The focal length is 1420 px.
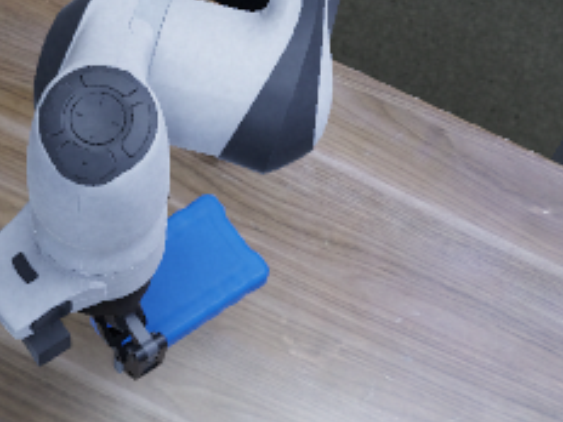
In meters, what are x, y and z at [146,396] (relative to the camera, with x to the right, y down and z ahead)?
(-0.113, 0.155, 1.203)

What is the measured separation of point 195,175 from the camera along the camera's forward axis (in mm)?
1291

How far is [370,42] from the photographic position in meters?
2.39

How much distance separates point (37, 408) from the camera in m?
1.19

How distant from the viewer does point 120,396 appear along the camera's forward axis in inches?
47.25

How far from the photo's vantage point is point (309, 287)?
1258mm

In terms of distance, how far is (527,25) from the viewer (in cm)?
243.4

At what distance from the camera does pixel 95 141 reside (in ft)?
2.64

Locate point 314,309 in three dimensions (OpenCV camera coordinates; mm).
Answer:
(28, 85, 1250)

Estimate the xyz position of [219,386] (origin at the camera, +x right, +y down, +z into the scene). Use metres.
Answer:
(-0.053, 0.148, 1.213)

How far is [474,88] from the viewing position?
2.37m

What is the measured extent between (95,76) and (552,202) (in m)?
0.62

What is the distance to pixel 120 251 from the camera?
0.89 metres
